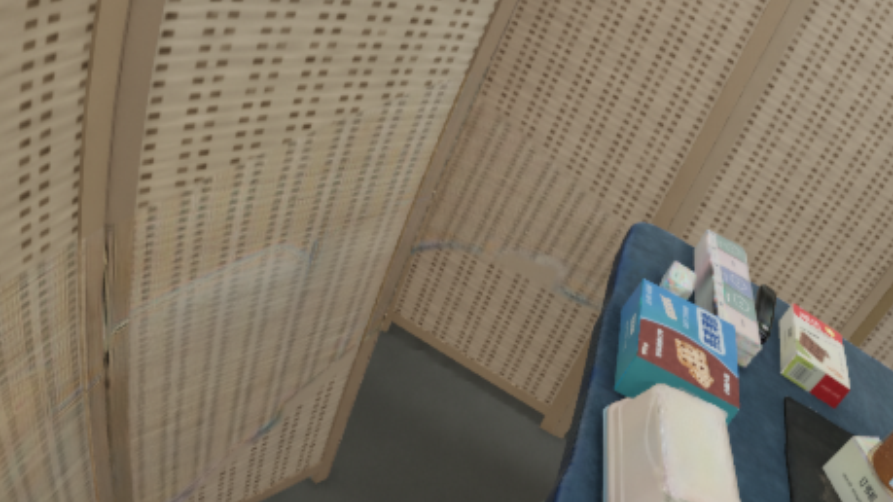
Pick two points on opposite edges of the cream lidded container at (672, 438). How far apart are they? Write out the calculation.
Real size ≈ 11.6 cm
Edge pixels: (607, 476), (735, 476)
Size in the image = 735 − 607 = 128 px
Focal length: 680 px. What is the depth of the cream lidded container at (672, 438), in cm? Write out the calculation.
Depth = focal length × real size ÷ size in the image = 680 × 11.6 ÷ 128 = 61.6 cm
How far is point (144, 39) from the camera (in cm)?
46.1
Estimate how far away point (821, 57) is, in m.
1.109
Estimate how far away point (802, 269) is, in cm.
139.1
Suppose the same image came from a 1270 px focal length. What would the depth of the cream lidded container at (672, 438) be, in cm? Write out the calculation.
Depth = focal length × real size ÷ size in the image = 1270 × 11.6 ÷ 128 = 115.1 cm
